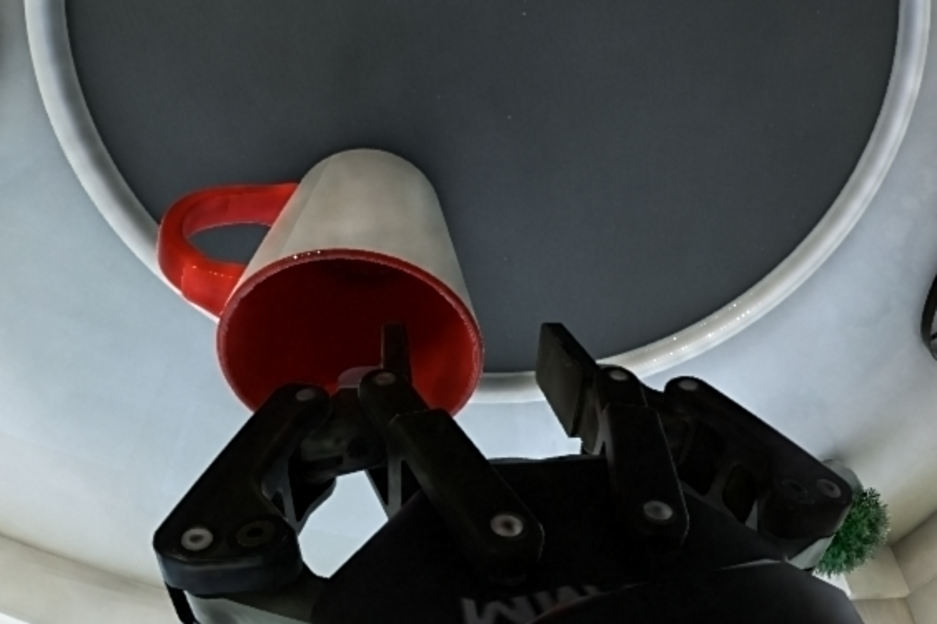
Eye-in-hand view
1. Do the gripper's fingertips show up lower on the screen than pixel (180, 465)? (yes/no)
No
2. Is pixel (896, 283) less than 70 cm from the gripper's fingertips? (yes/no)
Yes
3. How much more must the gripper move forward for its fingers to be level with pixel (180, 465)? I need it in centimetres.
Roughly 20 cm
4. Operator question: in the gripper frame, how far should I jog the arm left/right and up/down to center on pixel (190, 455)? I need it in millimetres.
193 mm left, 178 mm down
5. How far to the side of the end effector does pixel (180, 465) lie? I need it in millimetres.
208 mm left
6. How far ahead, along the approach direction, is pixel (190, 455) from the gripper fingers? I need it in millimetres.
Roughly 199 mm
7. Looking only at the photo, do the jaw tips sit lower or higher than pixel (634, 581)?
Higher
